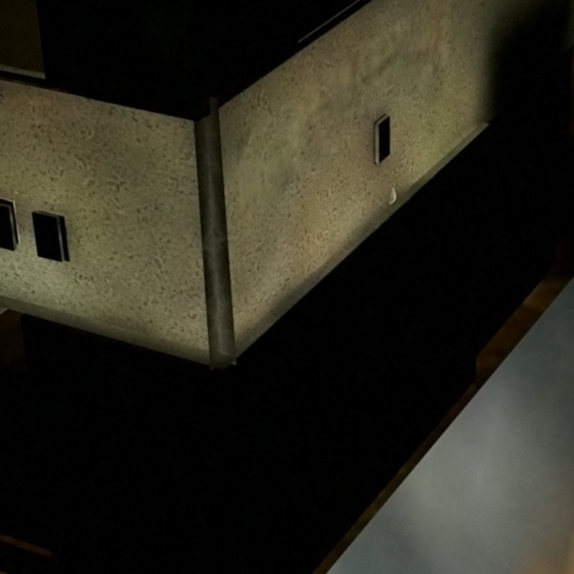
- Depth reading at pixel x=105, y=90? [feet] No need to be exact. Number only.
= 12
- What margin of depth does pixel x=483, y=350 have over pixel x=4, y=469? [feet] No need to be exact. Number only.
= 3
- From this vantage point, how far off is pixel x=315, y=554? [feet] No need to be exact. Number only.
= 15
